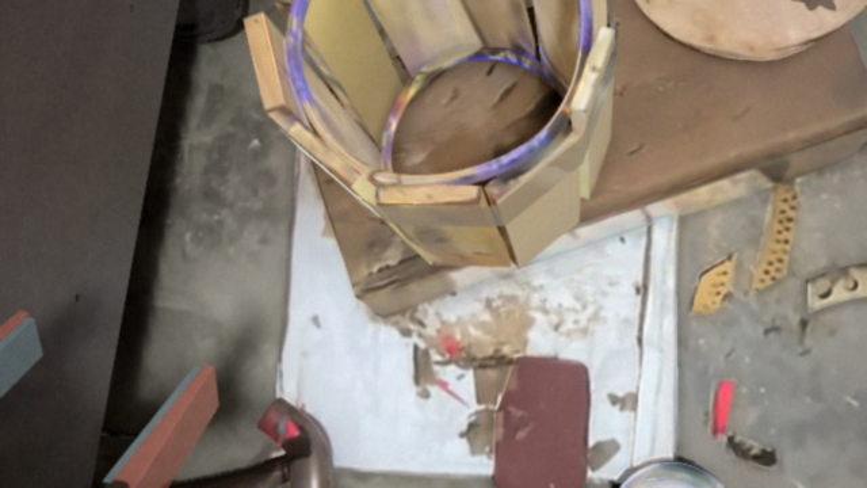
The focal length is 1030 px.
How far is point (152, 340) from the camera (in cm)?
83.9
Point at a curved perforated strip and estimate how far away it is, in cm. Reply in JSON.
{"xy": [835, 286], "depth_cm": 75.0}
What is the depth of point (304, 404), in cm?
80.0
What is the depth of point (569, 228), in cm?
69.8
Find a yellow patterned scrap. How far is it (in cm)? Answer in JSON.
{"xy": [779, 254], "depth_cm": 76.3}
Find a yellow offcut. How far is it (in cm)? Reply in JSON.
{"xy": [715, 274], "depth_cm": 76.7}
